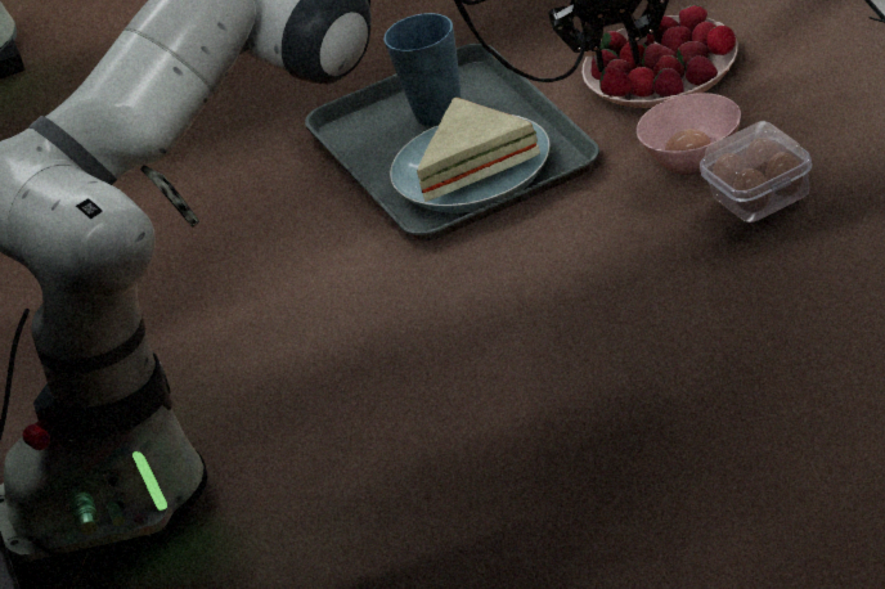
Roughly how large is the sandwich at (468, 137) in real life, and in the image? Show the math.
Real size ≈ 12.0 cm
Edges: (421, 157), (518, 118)
Apparent size = √((518 − 421)² + (157 − 118)²) = 105 px
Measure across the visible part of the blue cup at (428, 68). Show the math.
Real size ≈ 7.1 cm
Edges: (399, 80), (456, 58)
Apparent size = √((456 − 399)² + (80 − 58)²) = 61 px
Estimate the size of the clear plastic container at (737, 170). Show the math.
Real size ≈ 10.5 cm
Edges: (710, 183), (797, 142)
Apparent size = √((797 − 710)² + (183 − 142)²) = 96 px
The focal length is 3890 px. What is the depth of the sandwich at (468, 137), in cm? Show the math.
Depth = focal length × real size ÷ apparent size = 3890 × 12.0 ÷ 105 = 444.6 cm
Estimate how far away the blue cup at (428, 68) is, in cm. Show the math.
Depth = focal length × real size ÷ apparent size = 3890 × 7.1 ÷ 61 = 452.8 cm
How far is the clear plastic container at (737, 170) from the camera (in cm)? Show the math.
Depth = focal length × real size ÷ apparent size = 3890 × 10.5 ÷ 96 = 425.5 cm
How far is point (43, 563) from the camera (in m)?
3.944
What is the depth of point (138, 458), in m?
3.917
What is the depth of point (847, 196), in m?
4.237
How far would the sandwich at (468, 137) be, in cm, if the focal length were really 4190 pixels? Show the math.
Depth = focal length × real size ÷ apparent size = 4190 × 12.0 ÷ 105 = 478.9 cm
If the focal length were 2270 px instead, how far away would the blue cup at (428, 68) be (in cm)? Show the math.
Depth = focal length × real size ÷ apparent size = 2270 × 7.1 ÷ 61 = 264.2 cm
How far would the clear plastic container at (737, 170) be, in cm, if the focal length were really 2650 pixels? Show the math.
Depth = focal length × real size ÷ apparent size = 2650 × 10.5 ÷ 96 = 289.8 cm
